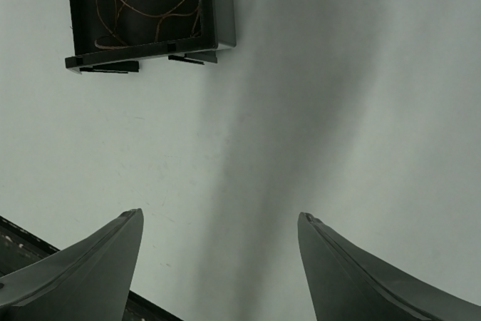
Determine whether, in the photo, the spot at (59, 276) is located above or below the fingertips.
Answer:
below
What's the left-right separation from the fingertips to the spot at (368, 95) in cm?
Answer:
right: 12.0
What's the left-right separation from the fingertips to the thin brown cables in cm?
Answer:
left: 8.7
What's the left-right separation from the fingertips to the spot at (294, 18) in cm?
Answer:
right: 6.2
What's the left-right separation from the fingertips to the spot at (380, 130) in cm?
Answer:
right: 13.1
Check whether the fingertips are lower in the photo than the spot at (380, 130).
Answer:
yes
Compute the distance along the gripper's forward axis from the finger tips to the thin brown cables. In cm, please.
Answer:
14.3
